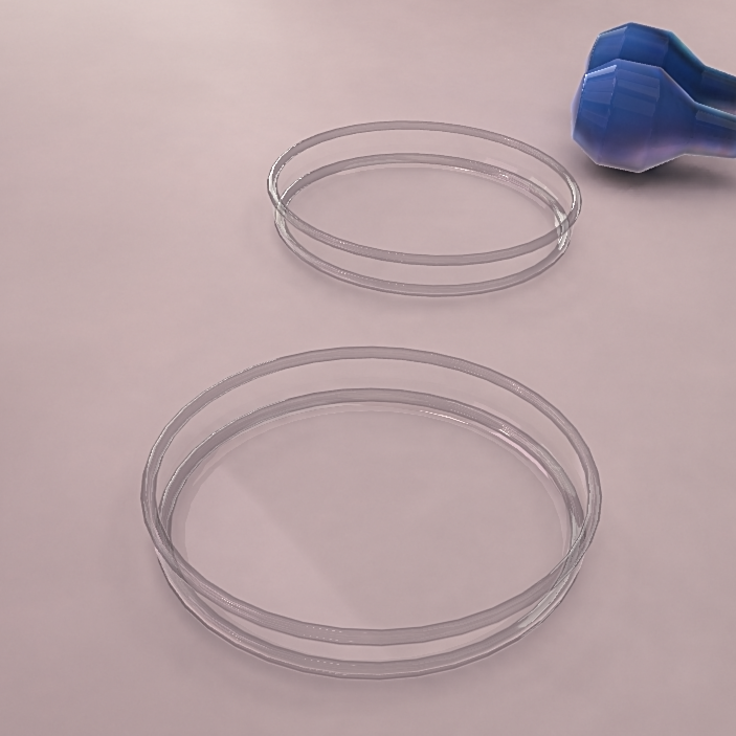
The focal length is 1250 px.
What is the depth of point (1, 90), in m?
0.41
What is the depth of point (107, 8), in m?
0.48
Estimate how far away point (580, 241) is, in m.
0.35
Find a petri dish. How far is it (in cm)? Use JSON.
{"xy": [377, 573], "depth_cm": 23.2}
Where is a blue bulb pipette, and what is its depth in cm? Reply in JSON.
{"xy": [633, 106], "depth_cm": 37.5}
